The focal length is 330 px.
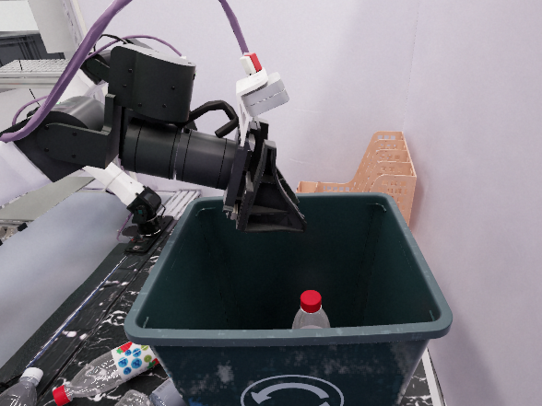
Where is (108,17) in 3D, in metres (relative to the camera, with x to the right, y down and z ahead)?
(-0.105, -0.121, 0.233)

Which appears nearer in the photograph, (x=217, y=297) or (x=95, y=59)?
(x=217, y=297)

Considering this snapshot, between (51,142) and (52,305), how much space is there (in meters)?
0.702

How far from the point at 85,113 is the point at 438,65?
0.655 metres

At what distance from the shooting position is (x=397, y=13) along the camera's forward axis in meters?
0.922

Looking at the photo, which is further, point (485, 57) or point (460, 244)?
point (460, 244)

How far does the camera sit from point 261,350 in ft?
1.042

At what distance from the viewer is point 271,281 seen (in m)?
0.595

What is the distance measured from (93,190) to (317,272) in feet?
3.832

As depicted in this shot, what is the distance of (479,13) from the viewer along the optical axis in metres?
0.500

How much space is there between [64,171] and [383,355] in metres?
0.357

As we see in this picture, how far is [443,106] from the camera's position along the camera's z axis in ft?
2.094

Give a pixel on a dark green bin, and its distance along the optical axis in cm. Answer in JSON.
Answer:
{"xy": [332, 404], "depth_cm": 37.0}

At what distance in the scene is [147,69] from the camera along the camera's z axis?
0.308 metres

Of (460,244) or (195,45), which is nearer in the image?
(460,244)

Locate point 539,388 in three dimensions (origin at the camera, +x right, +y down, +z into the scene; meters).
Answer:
(0.298, 0.207, 0.341)

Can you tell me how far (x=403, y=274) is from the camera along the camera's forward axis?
1.317 feet

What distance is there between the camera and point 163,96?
1.045ft
